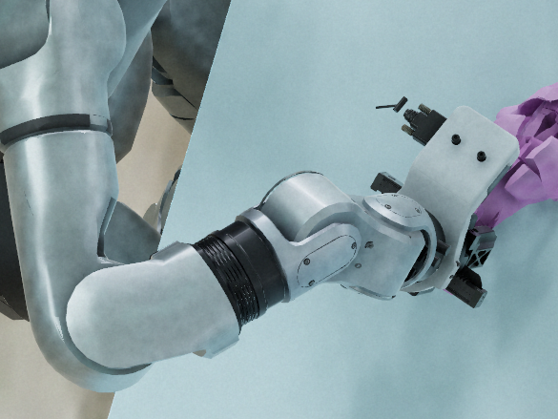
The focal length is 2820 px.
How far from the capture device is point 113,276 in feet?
5.338

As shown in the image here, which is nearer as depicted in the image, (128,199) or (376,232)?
(376,232)

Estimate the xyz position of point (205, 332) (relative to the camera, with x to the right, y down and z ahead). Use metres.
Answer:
(-0.042, 0.071, 1.629)

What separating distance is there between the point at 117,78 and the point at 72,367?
1.042ft

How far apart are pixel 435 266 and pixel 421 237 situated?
0.152ft

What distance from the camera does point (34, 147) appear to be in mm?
1638

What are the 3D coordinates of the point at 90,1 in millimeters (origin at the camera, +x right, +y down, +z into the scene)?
(-112, -123, 1668)

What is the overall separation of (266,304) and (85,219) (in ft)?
0.391

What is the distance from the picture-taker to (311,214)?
1658mm

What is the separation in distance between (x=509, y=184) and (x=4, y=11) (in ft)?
1.236

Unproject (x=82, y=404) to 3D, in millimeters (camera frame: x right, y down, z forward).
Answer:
(-190, 188, 2733)

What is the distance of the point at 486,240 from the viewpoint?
72.81 inches

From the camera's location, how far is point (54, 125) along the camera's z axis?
1639 millimetres

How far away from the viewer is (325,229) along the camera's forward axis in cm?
166.1

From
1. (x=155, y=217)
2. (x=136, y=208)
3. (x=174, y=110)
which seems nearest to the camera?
(x=174, y=110)

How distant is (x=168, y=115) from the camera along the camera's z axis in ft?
9.385

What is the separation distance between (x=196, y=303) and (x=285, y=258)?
0.062 metres

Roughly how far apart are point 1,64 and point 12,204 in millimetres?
86

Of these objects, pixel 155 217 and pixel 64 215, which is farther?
pixel 155 217

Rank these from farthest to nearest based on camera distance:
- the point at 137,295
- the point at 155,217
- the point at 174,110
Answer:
1. the point at 155,217
2. the point at 174,110
3. the point at 137,295

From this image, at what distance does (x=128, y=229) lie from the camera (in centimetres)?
205.1

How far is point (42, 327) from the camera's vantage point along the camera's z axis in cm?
162.7

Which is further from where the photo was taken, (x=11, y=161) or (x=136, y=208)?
(x=136, y=208)
